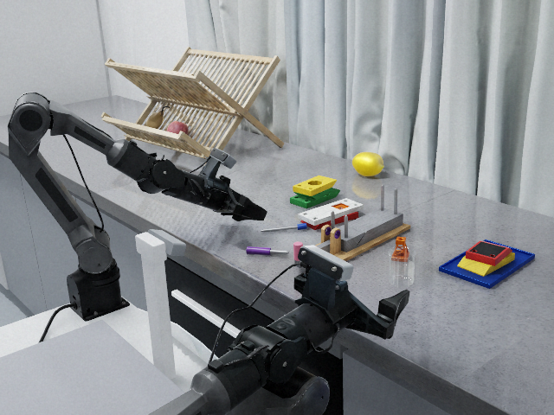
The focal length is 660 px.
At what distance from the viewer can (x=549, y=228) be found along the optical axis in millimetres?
1342

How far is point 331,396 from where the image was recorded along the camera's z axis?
1150 mm

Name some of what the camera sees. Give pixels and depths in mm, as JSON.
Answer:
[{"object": "yellow slab", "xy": [305, 188], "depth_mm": 1507}, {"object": "clear beaker", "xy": [402, 272], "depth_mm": 1120}, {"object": "white slab", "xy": [308, 216], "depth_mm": 1394}, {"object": "tray", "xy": [470, 277], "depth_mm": 1143}, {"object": "yellow lemon", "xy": [370, 163], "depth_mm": 1658}, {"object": "red slab", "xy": [473, 253], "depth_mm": 1176}]

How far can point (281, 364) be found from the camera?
0.778m

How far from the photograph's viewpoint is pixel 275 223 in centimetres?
143.2

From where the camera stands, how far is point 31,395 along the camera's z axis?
959 millimetres

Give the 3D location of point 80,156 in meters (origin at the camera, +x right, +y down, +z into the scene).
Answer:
(-0.600, -0.157, 1.997)

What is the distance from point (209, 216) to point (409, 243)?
45.6cm

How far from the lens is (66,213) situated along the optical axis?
47.79 inches

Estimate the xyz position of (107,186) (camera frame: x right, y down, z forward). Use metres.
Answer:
(-0.444, -0.056, 1.719)

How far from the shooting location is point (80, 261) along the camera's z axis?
1227 mm

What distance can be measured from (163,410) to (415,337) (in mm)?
439

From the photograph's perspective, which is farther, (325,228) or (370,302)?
(325,228)

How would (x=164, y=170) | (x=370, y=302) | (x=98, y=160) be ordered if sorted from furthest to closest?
(x=98, y=160)
(x=164, y=170)
(x=370, y=302)

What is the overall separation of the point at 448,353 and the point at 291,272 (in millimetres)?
354

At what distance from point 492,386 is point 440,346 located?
109 mm

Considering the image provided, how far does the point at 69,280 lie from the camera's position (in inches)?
50.02

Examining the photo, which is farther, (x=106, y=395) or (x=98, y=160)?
(x=98, y=160)
